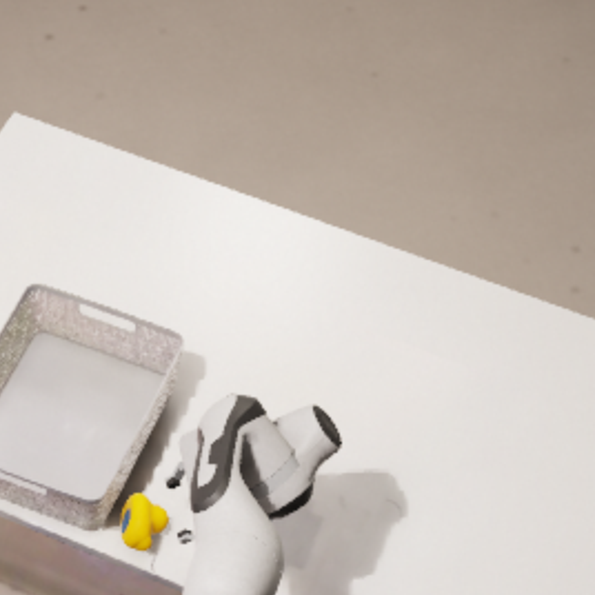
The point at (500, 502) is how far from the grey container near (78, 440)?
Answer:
About 0.69 metres.
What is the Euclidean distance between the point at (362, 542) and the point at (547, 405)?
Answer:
About 0.42 metres.
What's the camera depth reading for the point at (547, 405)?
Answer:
About 2.36 metres.
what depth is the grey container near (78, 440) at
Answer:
About 2.20 metres.
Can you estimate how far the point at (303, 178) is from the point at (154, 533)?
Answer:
About 1.66 metres.
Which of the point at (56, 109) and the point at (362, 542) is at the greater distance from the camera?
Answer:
The point at (56, 109).
